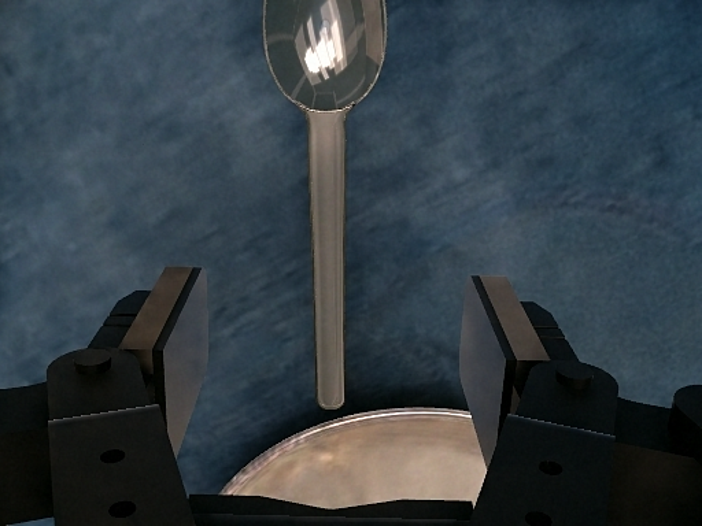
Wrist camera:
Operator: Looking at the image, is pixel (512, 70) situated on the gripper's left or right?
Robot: That's right.
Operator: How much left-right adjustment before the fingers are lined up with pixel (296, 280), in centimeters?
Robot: Approximately 1 cm left.
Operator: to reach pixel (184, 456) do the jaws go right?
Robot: no
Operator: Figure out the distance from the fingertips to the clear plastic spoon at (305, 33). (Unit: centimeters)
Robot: 9 cm.
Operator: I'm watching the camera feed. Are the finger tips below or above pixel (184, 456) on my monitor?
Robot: In the photo, the finger tips are above pixel (184, 456).
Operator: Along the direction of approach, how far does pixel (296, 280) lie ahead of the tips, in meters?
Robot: Something like 0.07 m.
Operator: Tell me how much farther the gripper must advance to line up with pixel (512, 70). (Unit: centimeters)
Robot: Approximately 7 cm.
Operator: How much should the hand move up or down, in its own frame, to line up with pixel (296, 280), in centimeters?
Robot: The gripper should go 2 cm down.
